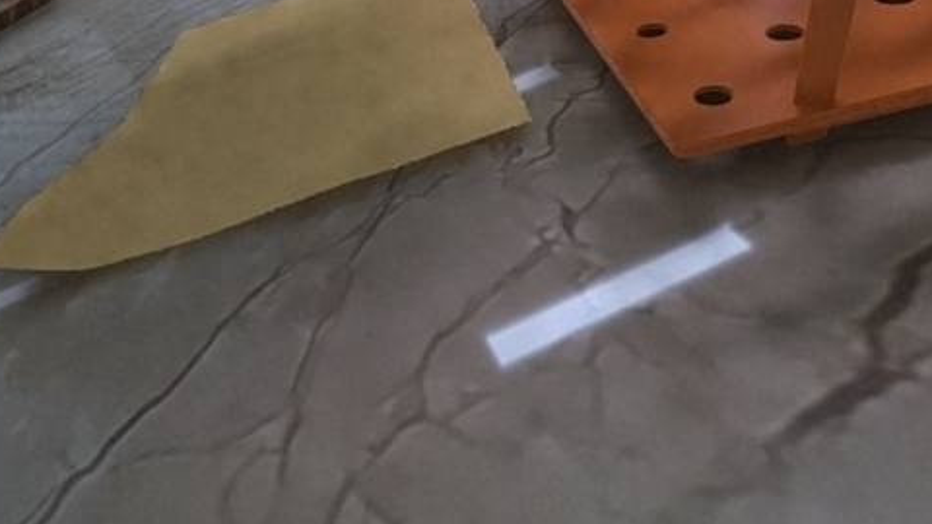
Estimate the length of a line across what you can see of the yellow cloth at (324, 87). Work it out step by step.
True span ≈ 15.5 cm
Opposite edges: (44, 186), (487, 30)
Span in the image = sqrt((487 - 44)^2 + (186 - 30)^2) = 470 px
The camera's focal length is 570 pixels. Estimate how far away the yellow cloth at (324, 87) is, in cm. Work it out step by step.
Distance = focal length * true span / span in the image = 570 * 15.5 / 470 = 18.8 cm
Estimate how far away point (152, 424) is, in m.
0.115
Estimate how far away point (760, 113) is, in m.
0.120
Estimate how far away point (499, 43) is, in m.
0.197
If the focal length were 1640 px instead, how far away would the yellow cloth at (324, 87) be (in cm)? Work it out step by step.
Distance = focal length * true span / span in the image = 1640 * 15.5 / 470 = 54.1 cm
